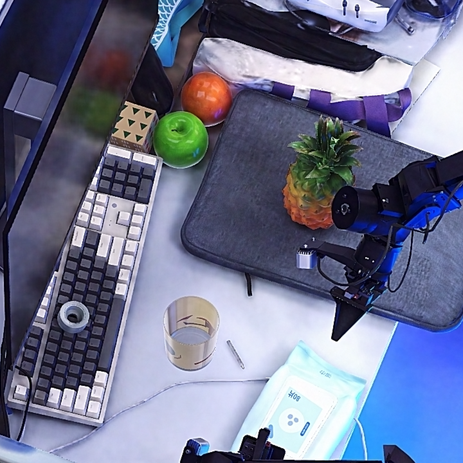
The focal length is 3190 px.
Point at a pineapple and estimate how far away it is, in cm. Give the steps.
Position in the image: (322, 162)
Endpoints: (288, 168), (355, 176)
Apparent span = √((355 - 288)² + (176 - 168)²) = 67 px
Physical span ≈ 9.8 cm
Distance = focal length × physical span / apparent span = 3190 × 9.8 / 67 = 466.6 cm
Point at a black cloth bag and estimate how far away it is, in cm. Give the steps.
Position in the image: (251, 33)
Endpoints: (201, 13), (374, 50)
Apparent span = √((374 - 201)² + (50 - 13)²) = 177 px
Physical span ≈ 26.7 cm
Distance = focal length × physical span / apparent span = 3190 × 26.7 / 177 = 481.2 cm
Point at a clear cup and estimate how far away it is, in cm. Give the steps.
Position in the image: (181, 317)
Endpoints: (191, 295), (191, 371)
Apparent span = 371 - 295 = 76 px
Physical span ≈ 11.2 cm
Distance = focal length × physical span / apparent span = 3190 × 11.2 / 76 = 470.1 cm
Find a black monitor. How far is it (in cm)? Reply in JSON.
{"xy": [100, 85], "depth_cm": 436.2}
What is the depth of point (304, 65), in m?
4.780
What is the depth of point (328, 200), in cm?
458.7
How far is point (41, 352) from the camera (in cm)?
451.1
